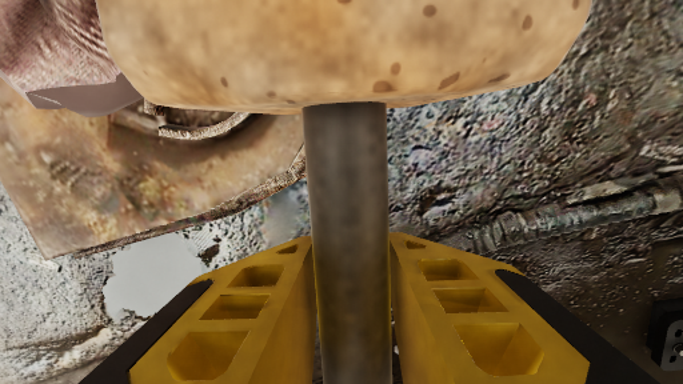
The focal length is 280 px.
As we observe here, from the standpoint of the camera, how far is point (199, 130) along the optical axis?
0.445 ft

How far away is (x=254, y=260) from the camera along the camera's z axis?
74 millimetres

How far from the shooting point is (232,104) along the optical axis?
6.4 cm

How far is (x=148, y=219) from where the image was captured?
0.163 m

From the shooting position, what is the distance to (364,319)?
0.076 meters

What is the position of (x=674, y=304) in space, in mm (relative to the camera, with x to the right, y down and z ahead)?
(333, 113, 277)

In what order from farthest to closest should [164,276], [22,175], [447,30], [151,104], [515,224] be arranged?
[164,276] > [515,224] > [22,175] > [151,104] > [447,30]

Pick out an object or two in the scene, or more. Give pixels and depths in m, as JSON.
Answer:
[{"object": "dark wrapped pipe", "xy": [603, 212], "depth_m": 0.235}]

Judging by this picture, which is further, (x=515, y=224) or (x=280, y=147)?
(x=515, y=224)

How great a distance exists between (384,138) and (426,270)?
1.41 inches

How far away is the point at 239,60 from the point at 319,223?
42 millimetres

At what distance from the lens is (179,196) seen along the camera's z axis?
0.156m

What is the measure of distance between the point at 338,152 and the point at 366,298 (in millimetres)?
39

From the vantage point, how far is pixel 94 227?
169 millimetres

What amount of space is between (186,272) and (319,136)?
11.95 inches

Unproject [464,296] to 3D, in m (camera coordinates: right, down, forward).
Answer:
(0.026, 0.022, 0.058)

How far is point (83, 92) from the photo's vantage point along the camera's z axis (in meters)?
0.122

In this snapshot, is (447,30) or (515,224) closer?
(447,30)
